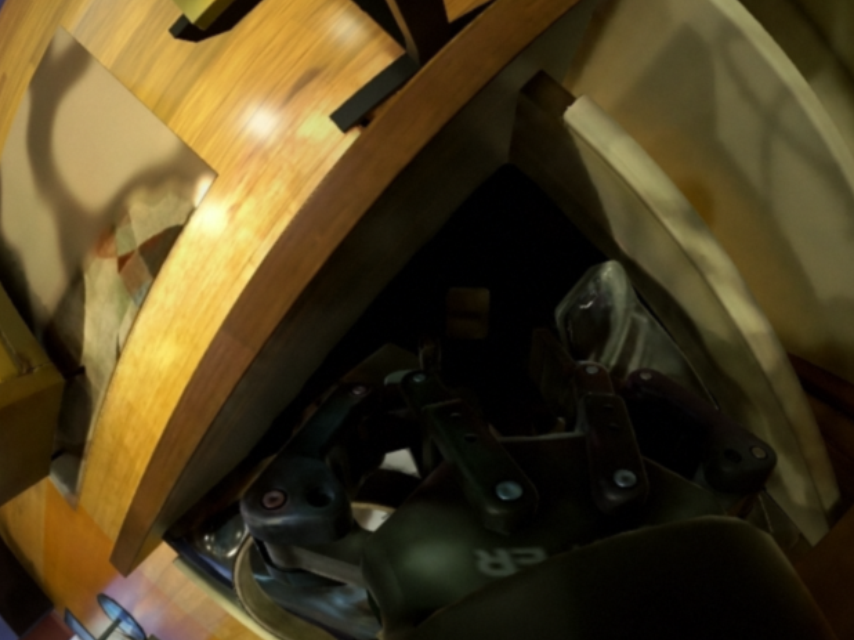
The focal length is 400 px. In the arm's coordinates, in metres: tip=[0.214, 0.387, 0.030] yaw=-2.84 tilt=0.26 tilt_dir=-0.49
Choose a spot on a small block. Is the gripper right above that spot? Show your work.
Small block: pixel (470, 310)
Going straight down, the gripper lands at: (484, 331)
Gap right in the picture: about -0.007 m
Gap up in the picture: about 0.012 m
Picture right, in the arm's axes = (cos(yaw), sin(yaw)) = (cos(-2.84), sin(-2.84)) = (-0.955, -0.297)
Picture up, in the arm's axes = (-sin(yaw), cos(yaw)) = (0.297, -0.955)
Move = gap right * picture right + gap up * picture up = -0.007 * (-0.955, -0.297) + 0.012 * (0.297, -0.955) = (0.010, -0.009) m
New position = tip + move = (0.214, 0.387) + (0.010, -0.009) = (0.224, 0.378) m
Length of the move = sqrt(0.010^2 + (-0.009)^2) = 0.013 m
Lined up (within 0.02 m)? 0.013 < 0.02, so yes
